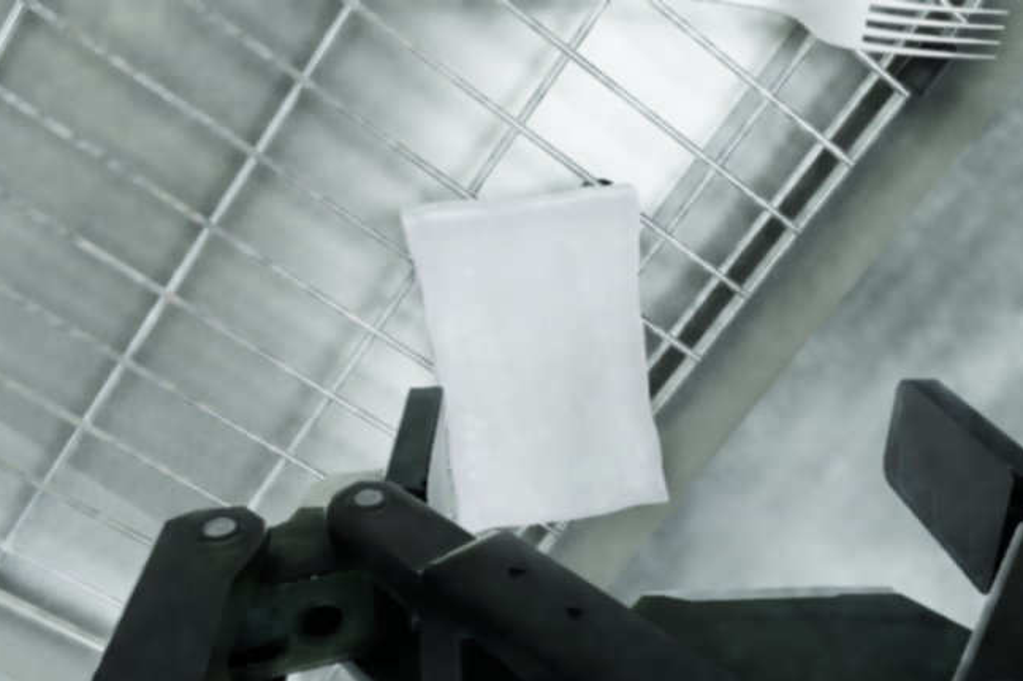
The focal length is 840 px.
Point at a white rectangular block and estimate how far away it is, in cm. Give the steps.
Location: (493, 312)
Endpoints: (518, 198), (561, 520)
Size in the image = √((561 − 518)² + (520 − 198)²) = 325 px
Actual size ≈ 10.6 cm
Distance from the camera = focal length × actual size / size in the image = 840 × 10.6 / 325 = 27.4 cm
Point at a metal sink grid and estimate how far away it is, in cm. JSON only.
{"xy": [922, 78], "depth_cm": 26.6}
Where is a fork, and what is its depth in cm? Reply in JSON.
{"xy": [830, 27], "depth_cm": 25.8}
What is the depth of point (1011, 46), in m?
0.268
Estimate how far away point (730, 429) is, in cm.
28.5
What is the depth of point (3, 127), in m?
0.275
